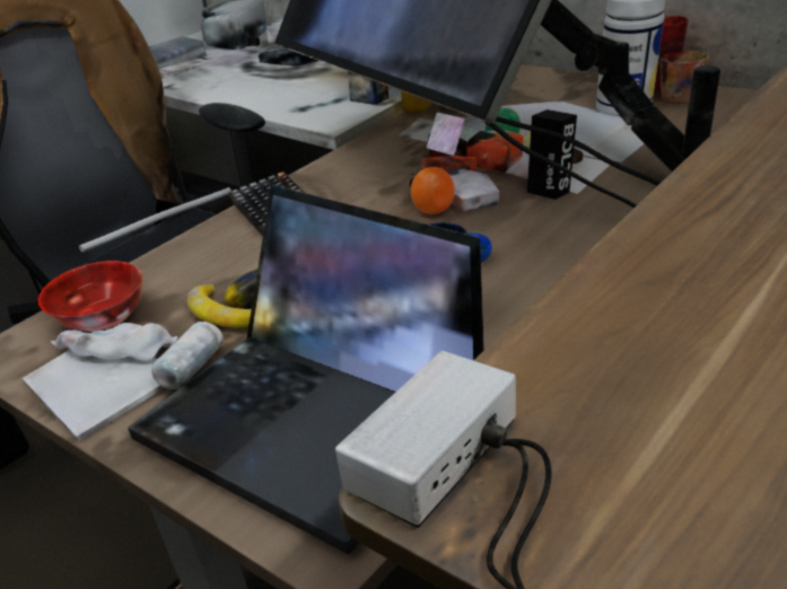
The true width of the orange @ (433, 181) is 71 millimetres.
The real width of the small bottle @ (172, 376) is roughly 46 millimetres.
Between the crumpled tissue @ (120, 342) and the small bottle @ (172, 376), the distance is 115 millimetres.
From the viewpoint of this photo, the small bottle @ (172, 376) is 947 millimetres away.
